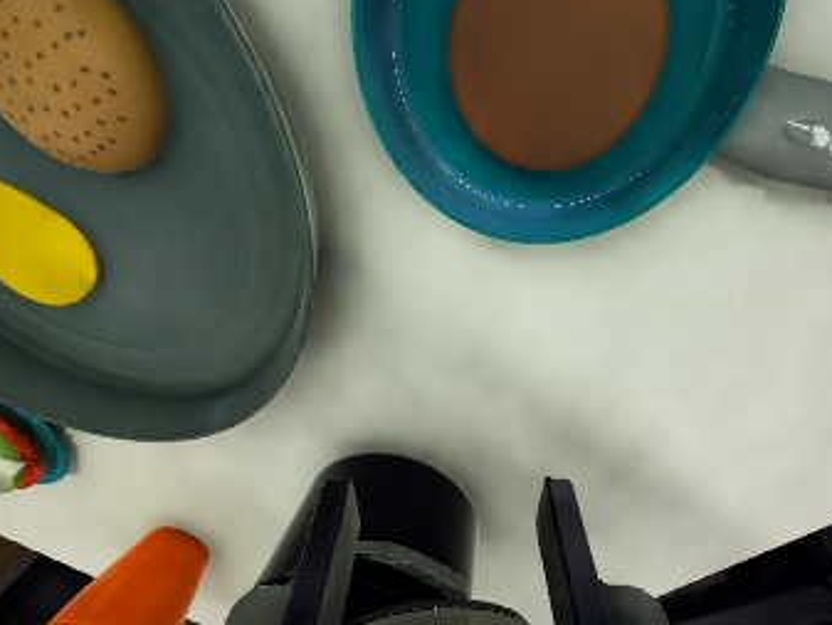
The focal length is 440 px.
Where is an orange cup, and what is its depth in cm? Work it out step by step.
Position in the image: (129, 621)
Edge pixels: (96, 576), (184, 621)
Size in the image = √((184 - 96)² + (621 - 576)²) = 99 px
True size ≈ 6.7 cm
Depth = focal length × true size / size in the image = 440 × 6.7 / 99 = 29.8 cm
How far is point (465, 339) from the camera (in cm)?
20.8
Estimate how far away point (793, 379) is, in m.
0.193
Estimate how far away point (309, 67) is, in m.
0.156
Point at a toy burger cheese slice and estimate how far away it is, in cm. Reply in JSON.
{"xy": [38, 243], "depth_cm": 20.3}
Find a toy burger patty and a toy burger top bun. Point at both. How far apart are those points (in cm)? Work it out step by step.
Toy burger patty: pixel (524, 40), depth ≈ 12.8 cm
Toy burger top bun: pixel (107, 97), depth ≈ 14.7 cm
Offset in the image plane ≈ 13.8 cm
Depth offset = 14.7 - 12.8 = 1.9 cm
Straight-line distance = √(offset in the image plane² + depth offset²) = √(13.8² + 1.9²) = 13.9 cm
